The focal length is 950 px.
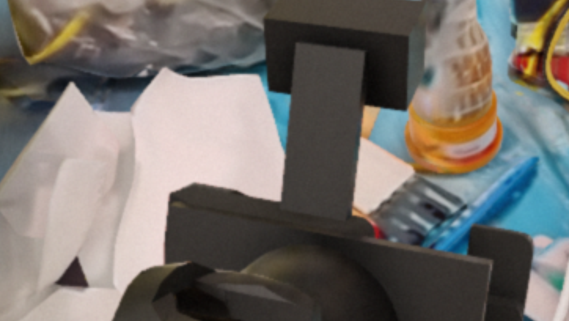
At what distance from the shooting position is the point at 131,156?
1.881ft

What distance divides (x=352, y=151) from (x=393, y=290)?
47 millimetres

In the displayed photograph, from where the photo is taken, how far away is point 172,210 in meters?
0.301

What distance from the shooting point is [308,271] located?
26.4 cm

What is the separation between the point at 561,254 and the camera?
0.478 meters

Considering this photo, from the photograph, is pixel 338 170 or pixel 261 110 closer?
pixel 338 170

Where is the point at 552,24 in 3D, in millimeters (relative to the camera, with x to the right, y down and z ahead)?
(169, -86, 597)

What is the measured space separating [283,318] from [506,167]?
349mm

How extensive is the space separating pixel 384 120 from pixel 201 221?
0.302 m

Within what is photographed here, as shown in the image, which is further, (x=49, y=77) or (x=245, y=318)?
(x=49, y=77)

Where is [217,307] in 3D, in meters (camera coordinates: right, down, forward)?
(-0.016, 0.034, 0.220)

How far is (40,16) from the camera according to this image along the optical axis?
2.043 ft

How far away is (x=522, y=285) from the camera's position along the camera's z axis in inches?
11.73

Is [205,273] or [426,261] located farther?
[426,261]

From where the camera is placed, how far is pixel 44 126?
551mm

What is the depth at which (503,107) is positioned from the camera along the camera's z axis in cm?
57.5

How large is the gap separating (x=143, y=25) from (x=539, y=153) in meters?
0.259
